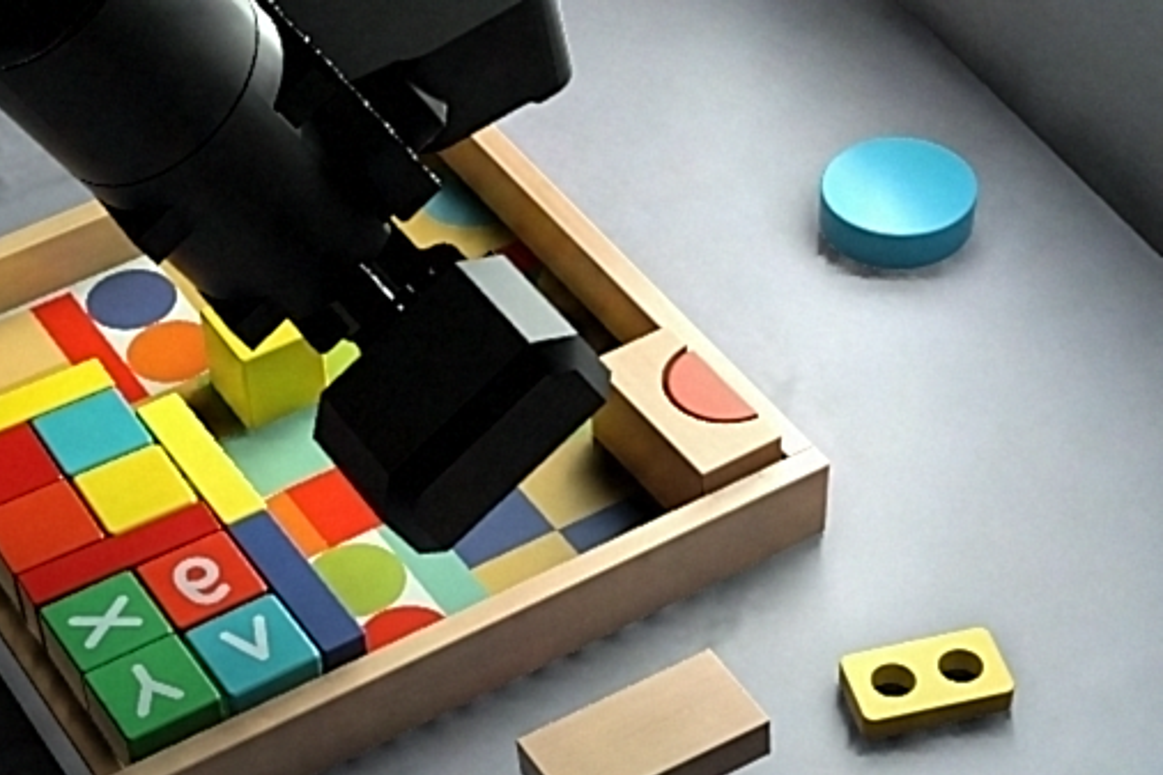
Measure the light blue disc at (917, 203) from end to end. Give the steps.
Real size ~ 5.1 cm
Edges: (818, 203), (976, 203)
Size in pixels = 976 - 818 = 158 px
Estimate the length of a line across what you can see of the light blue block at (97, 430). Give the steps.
Real size ~ 2.9 cm
Edges: (48, 457), (132, 411)
Size in pixels = sqrt((132 - 48)**2 + (457 - 411)**2) = 96 px
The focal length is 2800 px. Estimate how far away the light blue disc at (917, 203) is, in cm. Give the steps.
Distance from the camera = focal length * real size / size in pixels = 2800 * 5.1 / 158 = 90.4 cm
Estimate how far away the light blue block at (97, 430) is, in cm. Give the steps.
Distance from the camera = focal length * real size / size in pixels = 2800 * 2.9 / 96 = 84.6 cm
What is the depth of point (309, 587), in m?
0.790
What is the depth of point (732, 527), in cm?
81.5
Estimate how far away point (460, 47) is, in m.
0.645
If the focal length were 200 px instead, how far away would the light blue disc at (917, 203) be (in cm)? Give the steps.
Distance from the camera = focal length * real size / size in pixels = 200 * 5.1 / 158 = 6.5 cm
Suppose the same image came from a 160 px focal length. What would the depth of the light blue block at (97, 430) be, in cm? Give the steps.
Distance from the camera = focal length * real size / size in pixels = 160 * 2.9 / 96 = 4.8 cm
